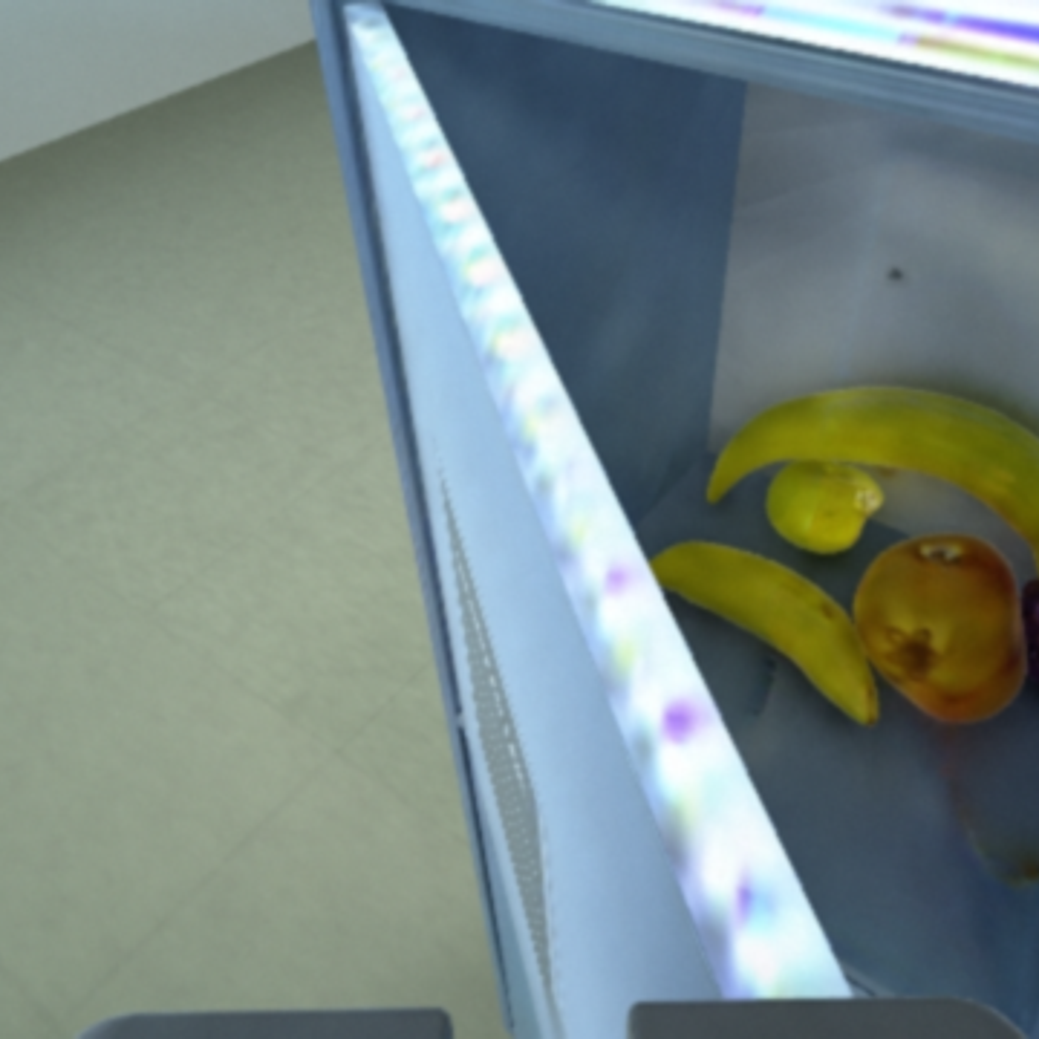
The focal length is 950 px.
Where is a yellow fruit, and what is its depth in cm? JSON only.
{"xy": [708, 578], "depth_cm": 47.2}
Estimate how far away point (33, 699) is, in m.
1.605
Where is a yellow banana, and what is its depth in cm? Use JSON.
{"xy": [821, 431], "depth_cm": 47.8}
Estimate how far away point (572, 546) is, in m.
0.099
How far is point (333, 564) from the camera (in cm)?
181.4
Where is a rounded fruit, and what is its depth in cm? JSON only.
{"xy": [948, 593], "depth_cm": 39.7}
